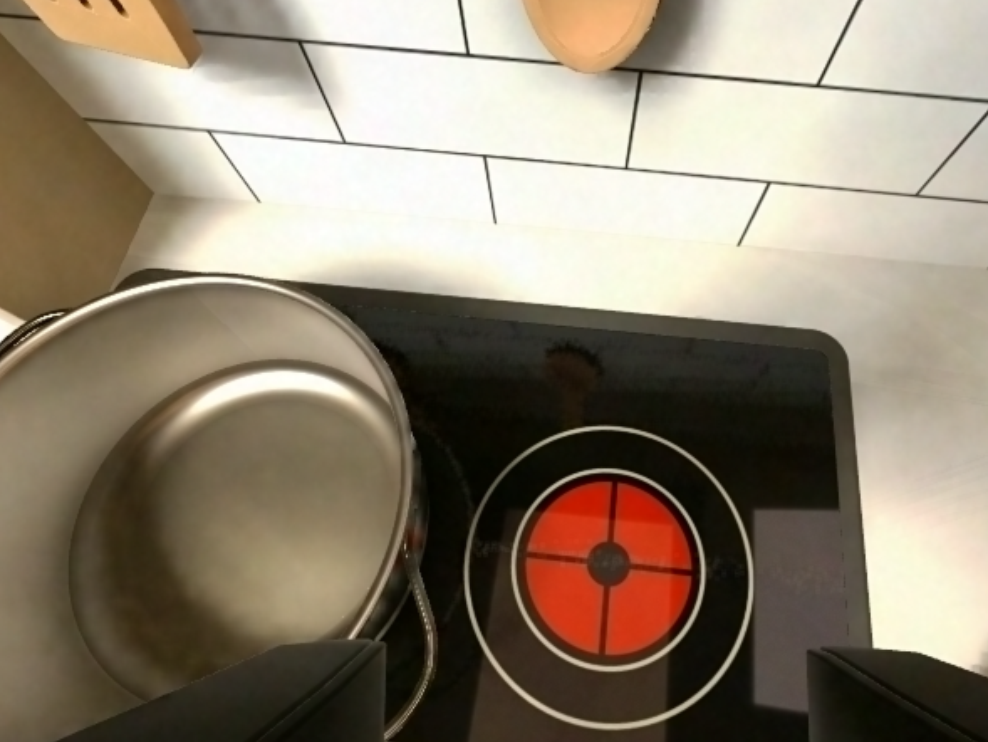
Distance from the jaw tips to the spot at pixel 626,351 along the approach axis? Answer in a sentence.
Looking down the gripper's axis, the fingertips are behind the spot at pixel 626,351 by 12.9 centimetres.
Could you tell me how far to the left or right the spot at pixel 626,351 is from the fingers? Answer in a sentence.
To line the gripper up with the spot at pixel 626,351, it needs to move 1.9 centimetres right.
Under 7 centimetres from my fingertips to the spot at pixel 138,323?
no
